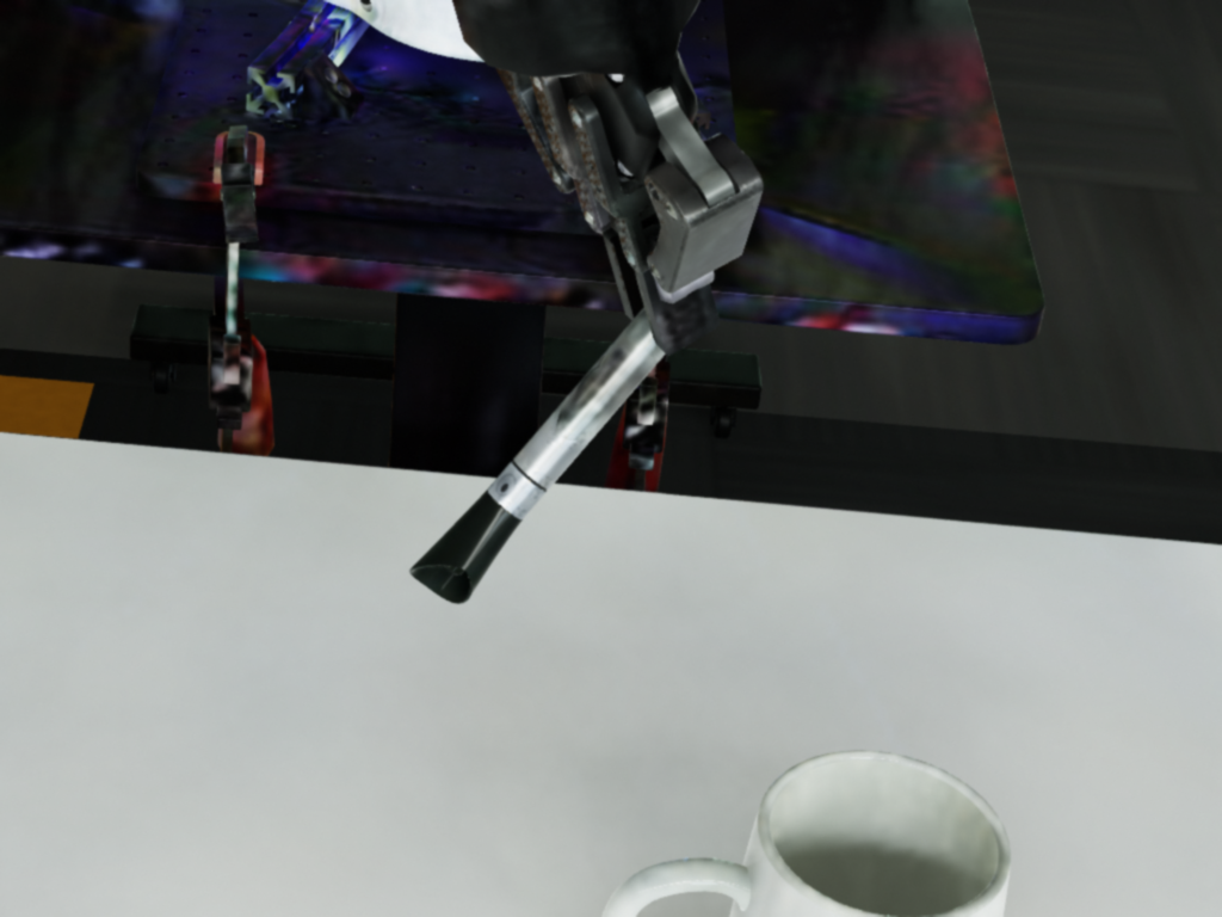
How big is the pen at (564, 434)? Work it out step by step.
Actual size ≈ 7.5 cm
Edges: (502, 507), (651, 334)
Size in the image = √((651 − 502)² + (507 − 334)²) = 228 px
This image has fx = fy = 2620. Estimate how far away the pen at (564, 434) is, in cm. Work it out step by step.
Depth = focal length × actual size ÷ size in the image = 2620 × 7.5 ÷ 228 = 86.2 cm
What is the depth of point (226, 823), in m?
1.012
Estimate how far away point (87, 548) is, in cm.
114.6
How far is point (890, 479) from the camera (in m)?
2.566
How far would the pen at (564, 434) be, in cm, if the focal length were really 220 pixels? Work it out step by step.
Depth = focal length × actual size ÷ size in the image = 220 × 7.5 ÷ 228 = 7.2 cm
